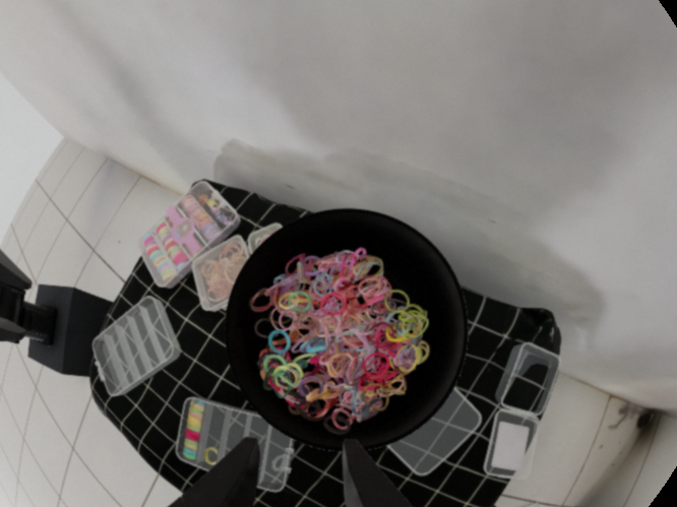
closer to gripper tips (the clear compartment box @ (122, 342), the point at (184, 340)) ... The point at (184, 340).
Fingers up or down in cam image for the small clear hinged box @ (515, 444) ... Down.
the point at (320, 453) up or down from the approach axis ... Down.
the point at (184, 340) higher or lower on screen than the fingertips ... Higher.
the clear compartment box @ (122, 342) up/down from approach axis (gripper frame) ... Down: 72mm.
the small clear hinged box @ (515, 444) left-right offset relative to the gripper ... Right: 187mm.
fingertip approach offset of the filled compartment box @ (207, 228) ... 235mm.
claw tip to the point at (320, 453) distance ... 200mm.
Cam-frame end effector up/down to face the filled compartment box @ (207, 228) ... Up.
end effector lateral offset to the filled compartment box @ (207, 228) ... Left: 115mm.
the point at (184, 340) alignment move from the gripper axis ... Left: 139mm, then down: 62mm.
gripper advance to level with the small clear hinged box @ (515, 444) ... 82mm.
